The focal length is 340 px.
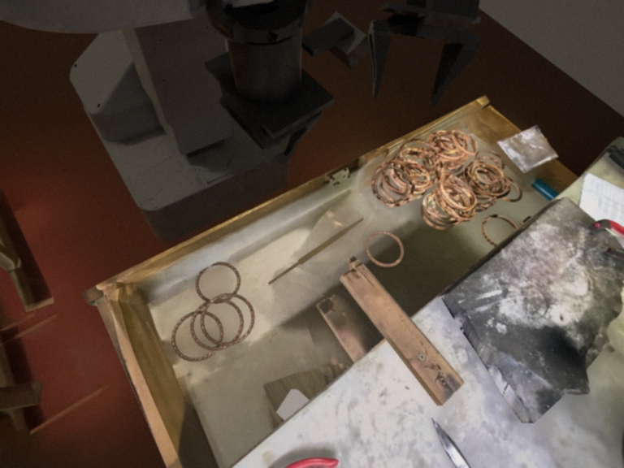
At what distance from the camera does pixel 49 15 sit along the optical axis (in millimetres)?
196

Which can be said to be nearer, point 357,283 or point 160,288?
point 357,283

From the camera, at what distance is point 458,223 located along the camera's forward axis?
535 mm

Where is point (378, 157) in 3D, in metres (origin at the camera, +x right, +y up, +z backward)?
(0.103, 0.120, -0.537)

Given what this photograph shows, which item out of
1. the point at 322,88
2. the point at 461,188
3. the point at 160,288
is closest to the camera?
the point at 322,88

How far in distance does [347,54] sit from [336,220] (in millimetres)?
245

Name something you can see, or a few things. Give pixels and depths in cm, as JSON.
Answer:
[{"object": "olive-brown file", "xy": [344, 231], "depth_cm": 49.8}, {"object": "clear plastic bag", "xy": [528, 145], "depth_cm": 58.1}, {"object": "soldering slab", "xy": [565, 268], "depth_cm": 38.5}, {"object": "wooden bench block", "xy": [372, 301], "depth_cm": 34.6}, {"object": "twisted ring", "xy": [252, 310], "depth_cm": 41.7}, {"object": "blue cylinder", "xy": [537, 187], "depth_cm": 57.3}]

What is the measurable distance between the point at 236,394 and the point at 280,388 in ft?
0.167

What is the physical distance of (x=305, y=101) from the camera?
0.290m

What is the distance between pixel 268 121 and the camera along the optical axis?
27.9 cm

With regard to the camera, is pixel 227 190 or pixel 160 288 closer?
pixel 160 288

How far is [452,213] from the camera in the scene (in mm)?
484

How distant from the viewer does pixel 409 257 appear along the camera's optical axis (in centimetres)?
49.7

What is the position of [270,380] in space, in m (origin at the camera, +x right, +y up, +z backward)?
(-0.047, -0.169, -0.398)

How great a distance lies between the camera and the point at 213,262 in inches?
17.66

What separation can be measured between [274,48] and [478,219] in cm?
43.2

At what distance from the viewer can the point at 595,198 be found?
46.3 centimetres

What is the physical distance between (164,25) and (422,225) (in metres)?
0.631
